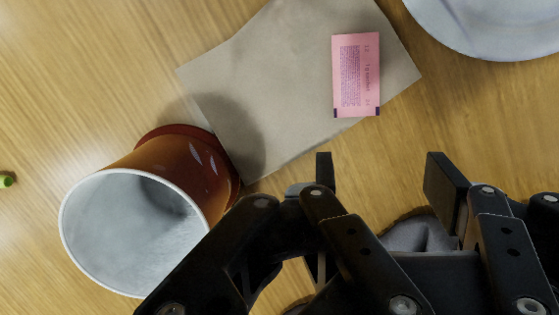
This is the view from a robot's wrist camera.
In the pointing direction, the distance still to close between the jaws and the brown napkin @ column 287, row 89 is 113 millimeters.
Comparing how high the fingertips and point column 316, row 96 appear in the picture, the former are lower.
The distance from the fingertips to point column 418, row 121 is 123 millimeters.
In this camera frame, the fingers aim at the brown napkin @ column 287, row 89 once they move up.
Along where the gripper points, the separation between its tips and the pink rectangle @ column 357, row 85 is 106 millimeters.
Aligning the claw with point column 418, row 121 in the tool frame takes 52 millimeters to the right and 13 millimeters down.
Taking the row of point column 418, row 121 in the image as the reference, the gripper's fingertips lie below it.
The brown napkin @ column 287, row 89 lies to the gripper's left.
